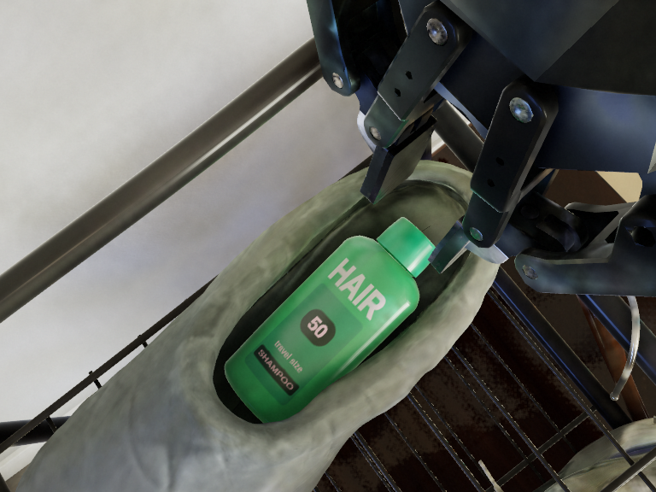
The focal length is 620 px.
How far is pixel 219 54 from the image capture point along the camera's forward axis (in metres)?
0.690

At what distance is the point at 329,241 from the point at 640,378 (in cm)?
41.6

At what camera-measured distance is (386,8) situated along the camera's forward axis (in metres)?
0.184

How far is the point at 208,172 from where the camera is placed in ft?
2.914

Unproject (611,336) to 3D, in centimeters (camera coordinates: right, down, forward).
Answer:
(16.3, 5.3, 34.7)

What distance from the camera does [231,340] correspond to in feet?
0.924

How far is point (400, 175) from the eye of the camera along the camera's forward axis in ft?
0.728

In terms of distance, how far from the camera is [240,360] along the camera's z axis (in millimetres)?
257

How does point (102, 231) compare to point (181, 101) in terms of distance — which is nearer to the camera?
point (102, 231)

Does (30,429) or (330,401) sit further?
(30,429)

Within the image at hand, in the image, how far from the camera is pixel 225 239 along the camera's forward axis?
112.4 cm

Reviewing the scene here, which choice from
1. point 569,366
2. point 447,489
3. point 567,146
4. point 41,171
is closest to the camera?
point 567,146

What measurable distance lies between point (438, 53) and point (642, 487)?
1.016ft

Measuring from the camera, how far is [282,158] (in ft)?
3.254

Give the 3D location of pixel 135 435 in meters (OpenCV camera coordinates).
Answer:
(-0.067, 0.066, 0.220)

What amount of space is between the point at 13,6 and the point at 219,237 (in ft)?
2.069

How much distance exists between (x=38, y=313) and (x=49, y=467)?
0.755m

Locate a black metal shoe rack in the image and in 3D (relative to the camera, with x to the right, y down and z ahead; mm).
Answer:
(71, 241), at (-89, -2, 220)
